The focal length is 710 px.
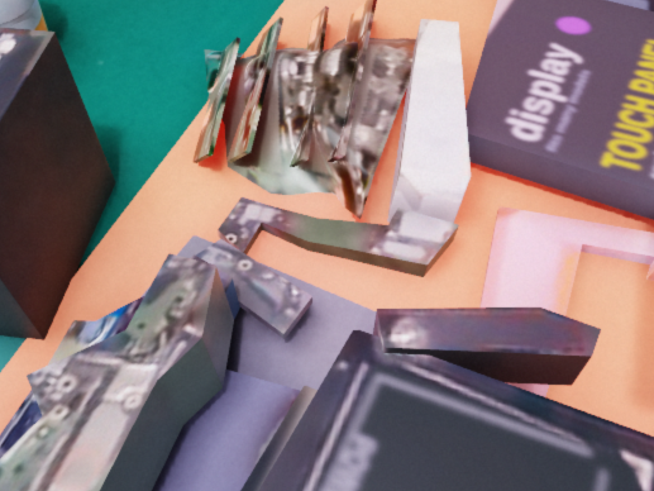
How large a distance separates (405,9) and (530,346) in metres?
0.183

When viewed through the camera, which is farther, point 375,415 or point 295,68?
point 295,68

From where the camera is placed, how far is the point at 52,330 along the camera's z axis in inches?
7.63

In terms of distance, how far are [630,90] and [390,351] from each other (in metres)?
0.153

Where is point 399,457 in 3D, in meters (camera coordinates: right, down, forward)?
(0.012, 0.037, 0.123)

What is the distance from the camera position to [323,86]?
0.767 feet

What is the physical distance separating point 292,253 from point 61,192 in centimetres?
6.7

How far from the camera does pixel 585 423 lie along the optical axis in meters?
0.130

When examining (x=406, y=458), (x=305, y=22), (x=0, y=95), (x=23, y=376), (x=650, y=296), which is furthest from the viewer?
(x=305, y=22)

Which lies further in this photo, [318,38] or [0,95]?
[318,38]

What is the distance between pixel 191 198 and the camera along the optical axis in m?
0.222

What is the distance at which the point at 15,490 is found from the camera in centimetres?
13.0

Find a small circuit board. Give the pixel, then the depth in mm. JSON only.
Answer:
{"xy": [256, 287], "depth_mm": 188}

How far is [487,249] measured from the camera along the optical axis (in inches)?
8.42

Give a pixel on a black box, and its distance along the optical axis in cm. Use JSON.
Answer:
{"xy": [33, 166], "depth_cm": 17.7}

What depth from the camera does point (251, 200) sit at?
217 millimetres

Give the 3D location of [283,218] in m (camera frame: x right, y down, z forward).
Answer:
(-0.013, -0.008, 0.213)

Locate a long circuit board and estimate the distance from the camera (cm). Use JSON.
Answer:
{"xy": [397, 244], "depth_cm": 20.6}

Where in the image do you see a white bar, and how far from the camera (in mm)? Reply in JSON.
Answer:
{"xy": [424, 147], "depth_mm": 207}

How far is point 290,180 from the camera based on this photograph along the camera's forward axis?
0.738ft

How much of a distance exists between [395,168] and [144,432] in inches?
4.86
